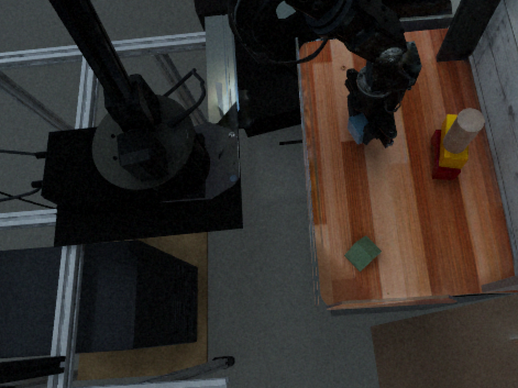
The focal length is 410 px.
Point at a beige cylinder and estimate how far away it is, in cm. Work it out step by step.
Position in the image: (461, 131)
Opposite edges: (456, 141), (477, 109)
Span in pixels = sqrt((477 - 456)^2 + (141 - 109)^2) = 38 px
Real span: about 4.0 cm
Distance from the camera = focal length * real span / span in pixels = 410 * 4.0 / 38 = 43.2 cm
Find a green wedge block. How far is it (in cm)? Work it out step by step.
Position in the image: (356, 252)
Opposite edges: (352, 262), (373, 242)
Span in pixels = sqrt((373 - 352)^2 + (262 - 242)^2) = 29 px
Real span: about 3.7 cm
Distance from the camera = focal length * real span / span in pixels = 410 * 3.7 / 29 = 52.3 cm
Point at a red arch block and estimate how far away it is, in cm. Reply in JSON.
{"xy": [452, 176], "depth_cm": 53.6}
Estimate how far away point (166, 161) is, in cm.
44.3
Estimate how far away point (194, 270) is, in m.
0.879
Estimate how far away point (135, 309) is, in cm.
59.8
